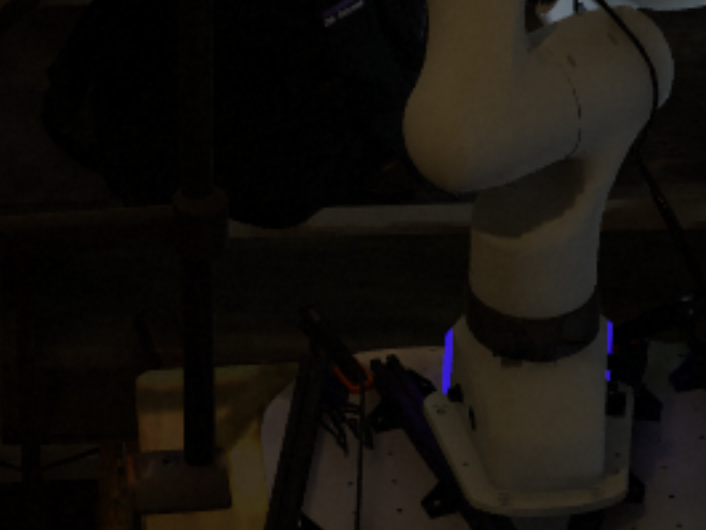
Operator: Please report the distance between the lens and the spot at [254, 403]. (Unit: m)
Robot: 3.90
Operator: distance from the spot at [195, 70] to the spot at [254, 403] in m?
Robot: 0.45
Operator: Distance of the spot at [440, 502] from camera < 7.9 m? Write 1 for yes and 0 for no.
Robot: 1
